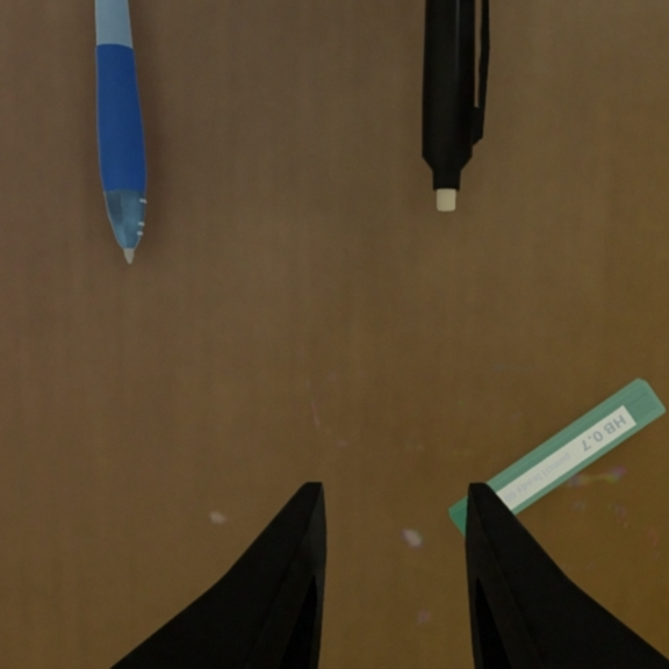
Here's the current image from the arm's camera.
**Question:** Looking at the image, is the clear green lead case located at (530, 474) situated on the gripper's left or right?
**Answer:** right

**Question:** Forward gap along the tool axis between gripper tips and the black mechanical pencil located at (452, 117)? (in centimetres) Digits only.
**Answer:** 5.8

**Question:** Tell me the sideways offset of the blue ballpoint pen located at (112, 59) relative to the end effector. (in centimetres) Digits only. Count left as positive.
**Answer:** 7.3

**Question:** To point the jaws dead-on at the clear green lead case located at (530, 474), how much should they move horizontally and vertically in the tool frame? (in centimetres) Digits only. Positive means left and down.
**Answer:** [-3.7, 4.2]

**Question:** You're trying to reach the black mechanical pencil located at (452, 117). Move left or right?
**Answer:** right

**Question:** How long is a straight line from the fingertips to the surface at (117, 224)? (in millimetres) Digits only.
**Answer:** 114

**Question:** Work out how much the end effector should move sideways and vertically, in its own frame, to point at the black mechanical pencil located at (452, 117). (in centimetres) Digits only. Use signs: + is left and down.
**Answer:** [-1.2, -5.3]

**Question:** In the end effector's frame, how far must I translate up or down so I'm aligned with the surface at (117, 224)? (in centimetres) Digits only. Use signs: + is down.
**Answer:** -2.1

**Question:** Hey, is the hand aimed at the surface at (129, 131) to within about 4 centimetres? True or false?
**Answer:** false

